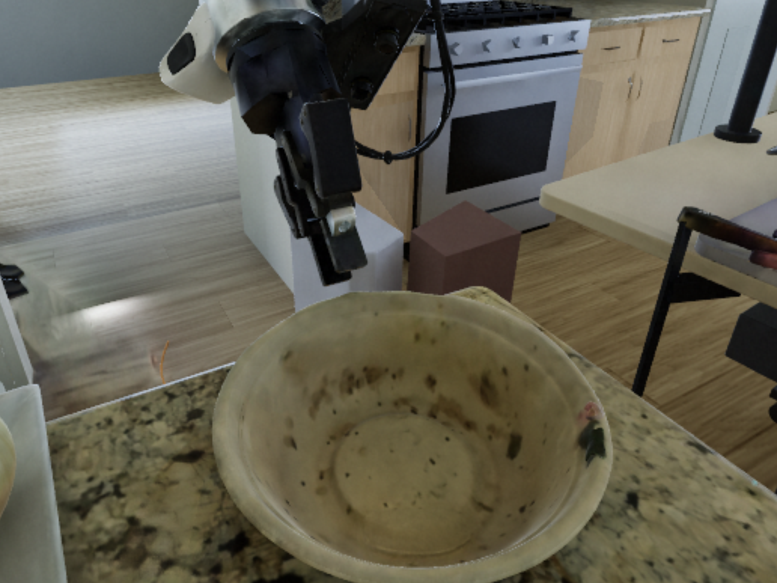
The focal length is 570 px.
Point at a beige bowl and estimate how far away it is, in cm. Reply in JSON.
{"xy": [416, 445], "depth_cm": 34.8}
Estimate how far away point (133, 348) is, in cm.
187.9
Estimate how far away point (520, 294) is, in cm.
214.3
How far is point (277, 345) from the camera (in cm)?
35.6
